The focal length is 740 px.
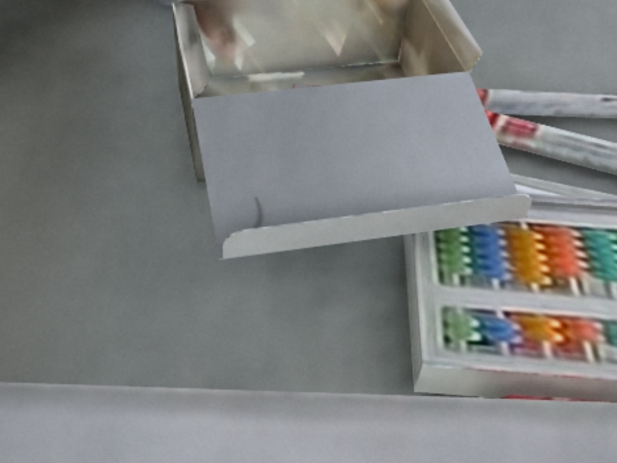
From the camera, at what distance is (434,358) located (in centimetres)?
30.0

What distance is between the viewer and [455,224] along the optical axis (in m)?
0.325

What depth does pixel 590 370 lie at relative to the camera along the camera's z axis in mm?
301

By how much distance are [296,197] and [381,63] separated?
0.563 ft

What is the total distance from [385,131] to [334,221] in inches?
2.63

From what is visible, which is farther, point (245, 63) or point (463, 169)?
point (245, 63)

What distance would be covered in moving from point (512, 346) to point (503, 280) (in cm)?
3.4

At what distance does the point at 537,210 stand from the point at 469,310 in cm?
7.2

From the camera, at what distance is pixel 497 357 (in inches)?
12.03

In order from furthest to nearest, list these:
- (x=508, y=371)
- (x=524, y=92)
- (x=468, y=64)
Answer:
(x=524, y=92) > (x=468, y=64) > (x=508, y=371)

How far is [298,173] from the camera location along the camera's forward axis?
13.01 inches

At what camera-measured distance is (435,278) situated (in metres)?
0.330

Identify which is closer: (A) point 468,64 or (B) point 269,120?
(B) point 269,120

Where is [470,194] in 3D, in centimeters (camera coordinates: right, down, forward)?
(7.3, -1.6, 33.5)

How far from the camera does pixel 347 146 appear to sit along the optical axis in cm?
34.1

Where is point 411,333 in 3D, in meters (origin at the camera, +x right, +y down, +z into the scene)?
(0.045, 0.045, 0.327)

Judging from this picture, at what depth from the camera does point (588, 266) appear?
0.339m
